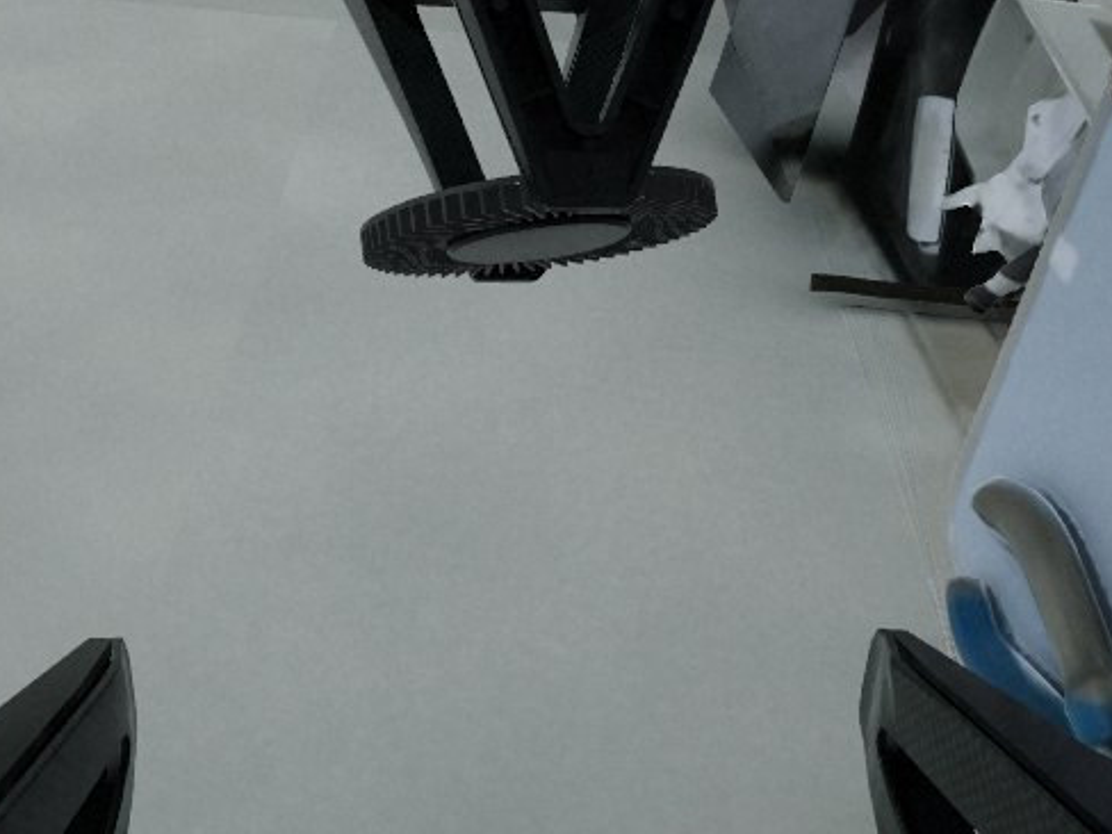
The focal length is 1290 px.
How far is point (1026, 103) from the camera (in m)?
0.869
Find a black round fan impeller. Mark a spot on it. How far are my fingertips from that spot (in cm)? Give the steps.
Where the fingertips would meet: pixel (504, 691), depth: about 15.4 cm
Black round fan impeller: pixel (427, 238), depth: about 20.0 cm
Ahead = object depth - fingertip depth = 20.0 - 15.4 = 4.6 cm
Right of the fingertips: about -1.0 cm
Down from the fingertips: about -5.8 cm
Total distance = sqrt(ahead^2 + right^2 + down^2) = sqrt(4.6^2 + (-1.0)^2 + (-5.8)^2) = 7.5 cm
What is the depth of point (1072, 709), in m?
0.316
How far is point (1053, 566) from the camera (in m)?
0.333
